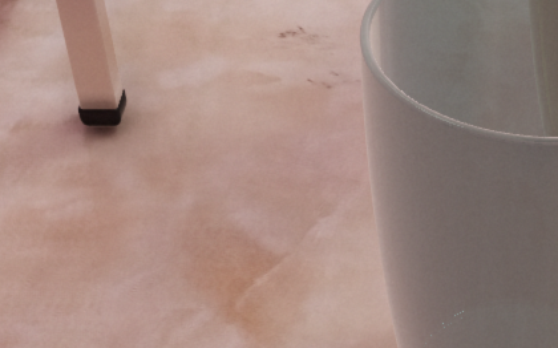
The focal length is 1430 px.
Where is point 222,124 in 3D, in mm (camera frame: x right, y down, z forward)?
(-19, -17, 477)

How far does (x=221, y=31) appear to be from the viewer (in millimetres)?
521

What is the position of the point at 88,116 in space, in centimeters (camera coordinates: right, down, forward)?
(-6.3, -1.9, 47.4)

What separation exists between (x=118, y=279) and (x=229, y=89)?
9.9cm

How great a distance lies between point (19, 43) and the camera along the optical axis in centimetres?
52.2

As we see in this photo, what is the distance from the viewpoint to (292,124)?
47.5cm

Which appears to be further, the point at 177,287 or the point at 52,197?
the point at 52,197

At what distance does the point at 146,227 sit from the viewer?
43.8cm

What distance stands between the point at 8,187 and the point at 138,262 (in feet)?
0.192

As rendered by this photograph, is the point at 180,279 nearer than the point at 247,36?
Yes

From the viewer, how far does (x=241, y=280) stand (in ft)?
1.369

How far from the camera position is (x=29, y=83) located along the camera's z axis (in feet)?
1.646

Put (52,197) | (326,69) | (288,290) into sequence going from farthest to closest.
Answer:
1. (326,69)
2. (52,197)
3. (288,290)

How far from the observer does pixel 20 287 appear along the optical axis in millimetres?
420

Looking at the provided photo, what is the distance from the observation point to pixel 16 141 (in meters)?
0.476

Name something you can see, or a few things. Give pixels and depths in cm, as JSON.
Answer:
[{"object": "silver dish rack", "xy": [93, 88], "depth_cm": 46.7}]

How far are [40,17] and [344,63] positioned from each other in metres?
0.119
